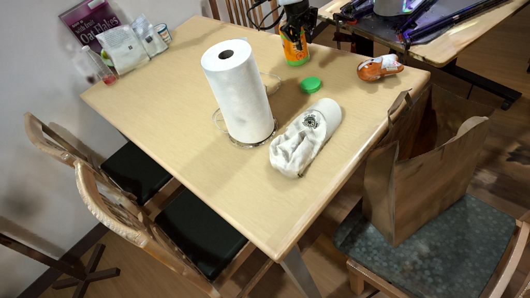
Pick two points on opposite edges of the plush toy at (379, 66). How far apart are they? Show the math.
Physical span ≈ 6.4 cm
Opposite edges: (376, 57), (382, 76)
Span in the image = √((382 - 376)² + (76 - 57)²) = 20 px
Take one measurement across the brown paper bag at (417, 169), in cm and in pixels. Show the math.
Physical span ≈ 47.9 cm
Opposite edges: (389, 243), (449, 91)
Span in the image = √((449 - 389)² + (243 - 91)²) = 163 px
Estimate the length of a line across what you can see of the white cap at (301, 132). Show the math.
Physical span ≈ 11.9 cm
Opposite edges: (289, 124), (321, 147)
Span in the image = √((321 - 289)² + (147 - 124)²) = 39 px
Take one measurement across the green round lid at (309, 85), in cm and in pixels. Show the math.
Physical span ≈ 7.1 cm
Opposite edges: (300, 85), (320, 85)
Span in the image = 320 - 300 = 20 px
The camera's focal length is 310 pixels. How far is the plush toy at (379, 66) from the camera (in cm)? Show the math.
Distance = focal length × physical span / span in the image = 310 × 6.4 / 20 = 99.2 cm
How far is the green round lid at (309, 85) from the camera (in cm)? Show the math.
Distance = focal length × physical span / span in the image = 310 × 7.1 / 20 = 110.0 cm
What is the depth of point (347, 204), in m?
1.596
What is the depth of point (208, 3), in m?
1.800
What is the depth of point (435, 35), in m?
1.132
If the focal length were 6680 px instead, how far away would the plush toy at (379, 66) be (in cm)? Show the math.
Distance = focal length × physical span / span in the image = 6680 × 6.4 / 20 = 2137.6 cm
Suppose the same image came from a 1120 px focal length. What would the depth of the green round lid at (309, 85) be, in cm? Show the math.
Distance = focal length × physical span / span in the image = 1120 × 7.1 / 20 = 397.6 cm
